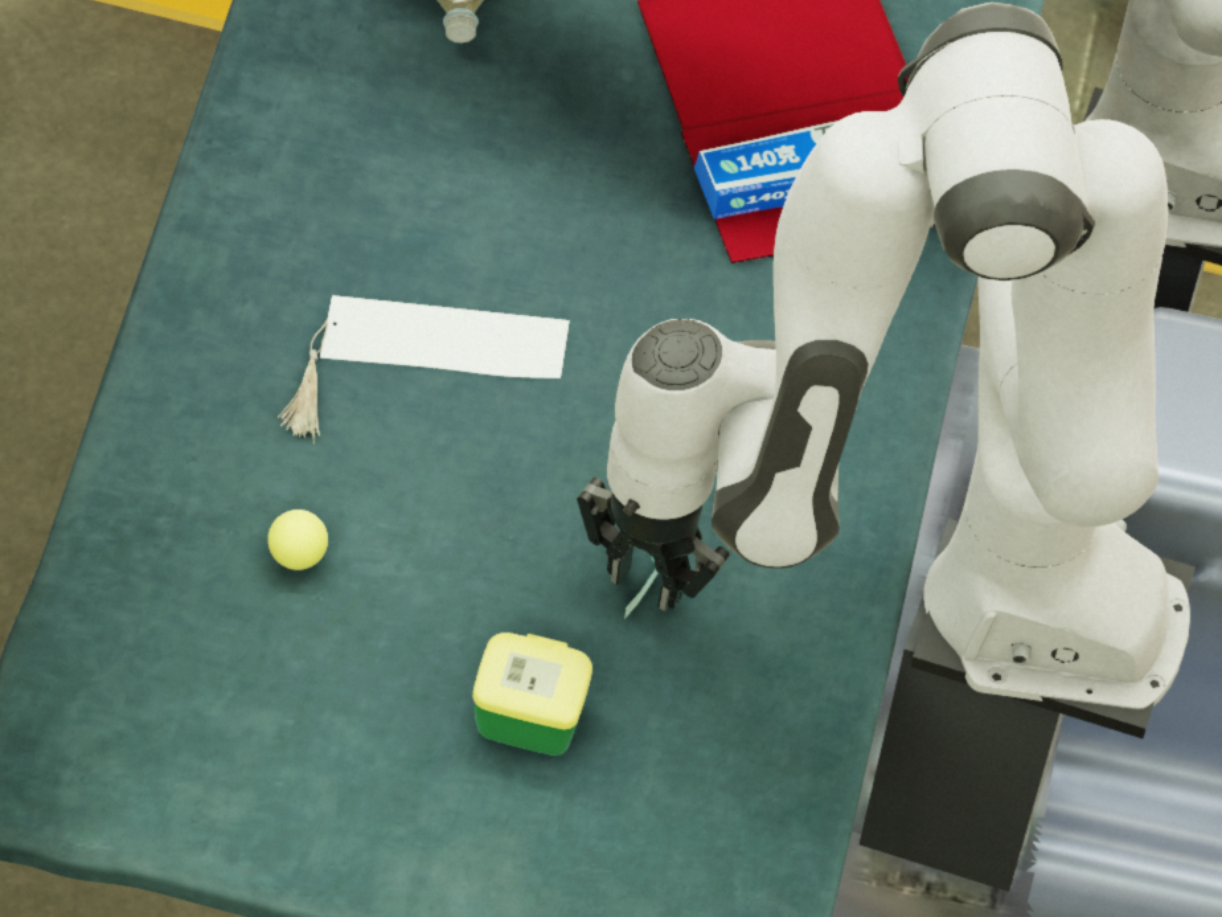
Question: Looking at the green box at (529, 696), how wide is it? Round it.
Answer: 0.1 m

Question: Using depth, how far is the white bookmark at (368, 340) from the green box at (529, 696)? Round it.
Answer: 0.4 m

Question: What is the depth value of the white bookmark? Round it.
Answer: 4.5 m

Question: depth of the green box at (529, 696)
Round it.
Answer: 4.2 m

